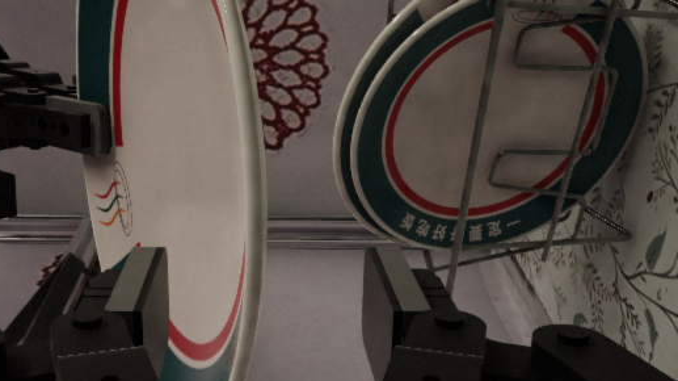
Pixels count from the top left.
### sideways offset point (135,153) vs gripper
left 52mm

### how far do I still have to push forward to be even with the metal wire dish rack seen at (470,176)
294mm

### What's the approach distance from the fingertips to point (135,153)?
184mm

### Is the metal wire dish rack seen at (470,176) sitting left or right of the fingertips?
right

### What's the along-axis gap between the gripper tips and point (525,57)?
332mm

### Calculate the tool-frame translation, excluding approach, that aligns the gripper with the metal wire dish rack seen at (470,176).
right 113mm / down 51mm

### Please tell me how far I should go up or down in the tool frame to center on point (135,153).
down 12mm

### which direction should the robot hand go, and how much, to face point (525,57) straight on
right 148mm / up 8mm

